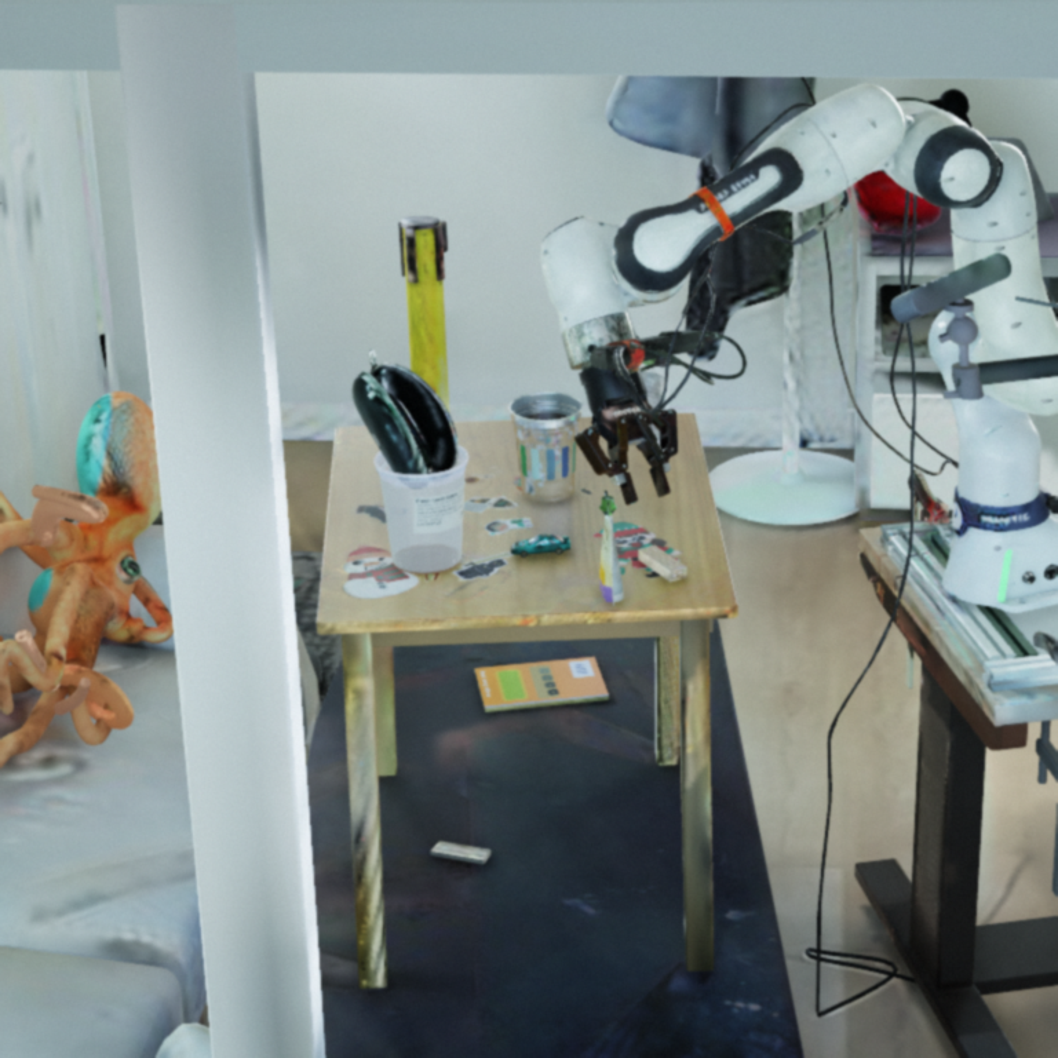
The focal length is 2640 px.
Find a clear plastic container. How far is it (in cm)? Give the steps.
Position in the image: (433, 510)
Edges: (385, 514), (463, 508)
Apparent size = √((463 − 385)² + (514 − 508)²) = 78 px
Real size ≈ 9.7 cm
Distance from the camera = focal length × real size ÷ apparent size = 2640 × 9.7 ÷ 78 = 328.3 cm
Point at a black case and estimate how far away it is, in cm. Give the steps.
Position in the image: (418, 433)
Edges: (370, 433), (436, 394)
Apparent size = √((436 − 370)² + (433 − 394)²) = 77 px
Real size ≈ 9.7 cm
Distance from the camera = focal length × real size ÷ apparent size = 2640 × 9.7 ÷ 77 = 332.6 cm
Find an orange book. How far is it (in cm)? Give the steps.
Position in the image: (550, 690)
Edges: (479, 690), (601, 678)
Apparent size = √((601 − 479)² + (690 − 678)²) = 123 px
Real size ≈ 19.2 cm
Distance from the camera = focal length × real size ÷ apparent size = 2640 × 19.2 ÷ 123 = 412.1 cm
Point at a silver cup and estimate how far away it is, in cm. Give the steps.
Position in the image: (553, 481)
Edges: (545, 391), (545, 502)
Apparent size = 502 − 391 = 111 px
Real size ≈ 14.9 cm
Distance from the camera = focal length × real size ÷ apparent size = 2640 × 14.9 ÷ 111 = 354.4 cm
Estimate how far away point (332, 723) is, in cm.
402.1
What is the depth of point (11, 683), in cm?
412.0
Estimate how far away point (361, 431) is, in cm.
367.7
